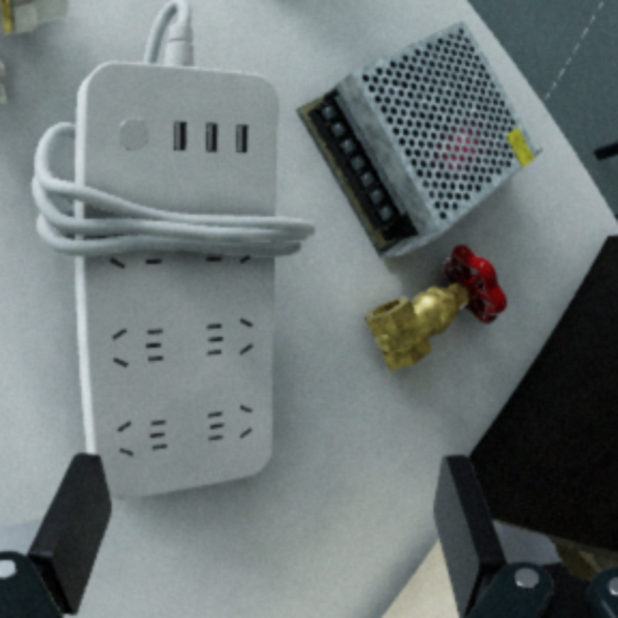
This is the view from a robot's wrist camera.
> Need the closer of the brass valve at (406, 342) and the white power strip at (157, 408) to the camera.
The white power strip
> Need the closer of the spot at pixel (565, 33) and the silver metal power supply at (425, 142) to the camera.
The silver metal power supply at (425, 142)
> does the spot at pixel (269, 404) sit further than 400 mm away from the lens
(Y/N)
N
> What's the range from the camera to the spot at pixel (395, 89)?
Approximately 30.5 cm
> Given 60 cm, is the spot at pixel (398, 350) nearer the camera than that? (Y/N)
Y
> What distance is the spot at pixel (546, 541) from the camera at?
Approximately 11.5 cm
